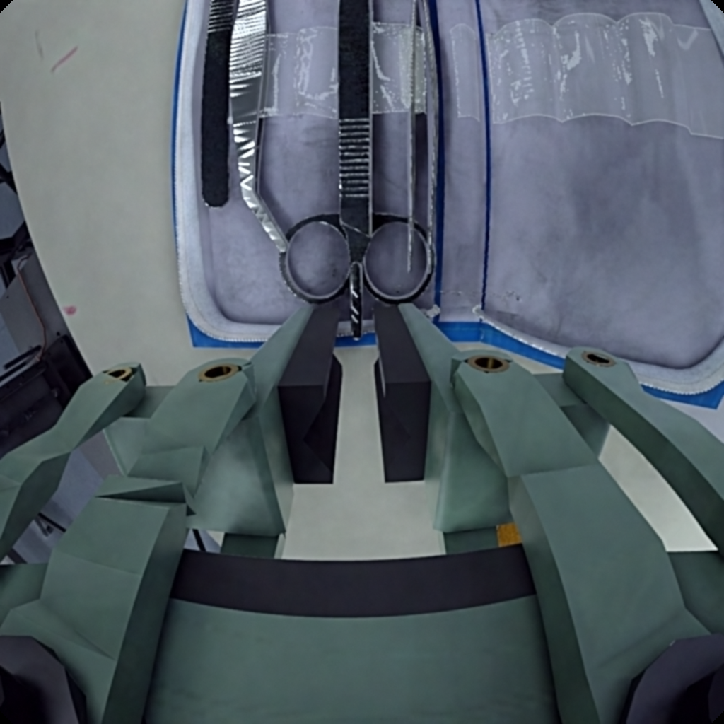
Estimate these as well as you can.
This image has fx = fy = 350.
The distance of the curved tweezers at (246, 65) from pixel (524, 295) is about 11 cm.
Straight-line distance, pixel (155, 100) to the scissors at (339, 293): 9 cm.
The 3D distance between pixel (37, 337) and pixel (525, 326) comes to 84 cm.
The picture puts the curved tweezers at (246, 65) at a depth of 7 cm.
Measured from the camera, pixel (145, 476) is 3 cm away.
